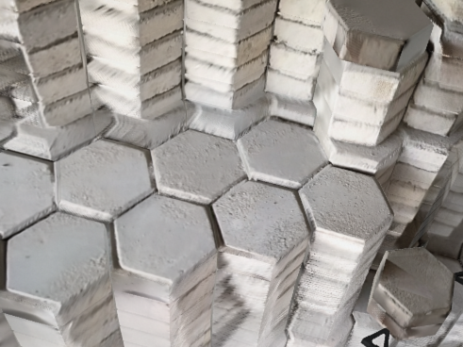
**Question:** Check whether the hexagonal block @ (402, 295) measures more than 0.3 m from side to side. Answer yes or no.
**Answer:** no

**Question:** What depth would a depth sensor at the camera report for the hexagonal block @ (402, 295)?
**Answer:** approximately 1.41 m

